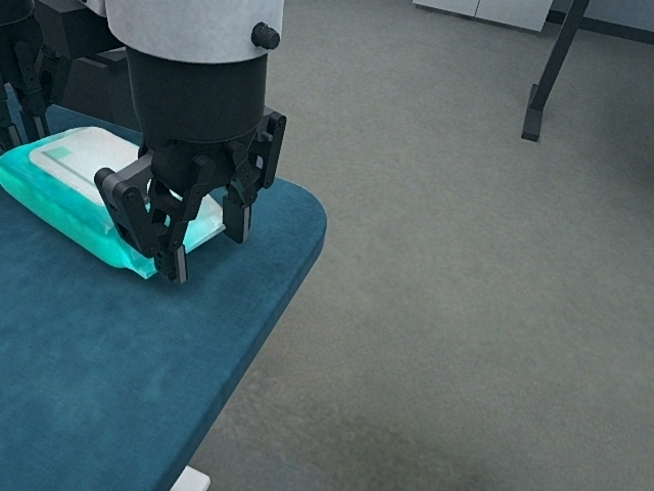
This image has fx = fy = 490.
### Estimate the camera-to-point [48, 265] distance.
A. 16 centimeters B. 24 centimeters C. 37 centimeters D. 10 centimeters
C. 37 centimeters

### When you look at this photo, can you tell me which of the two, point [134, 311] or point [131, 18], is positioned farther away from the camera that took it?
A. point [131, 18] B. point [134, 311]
B. point [134, 311]

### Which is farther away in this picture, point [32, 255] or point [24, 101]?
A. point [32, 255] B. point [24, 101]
B. point [24, 101]

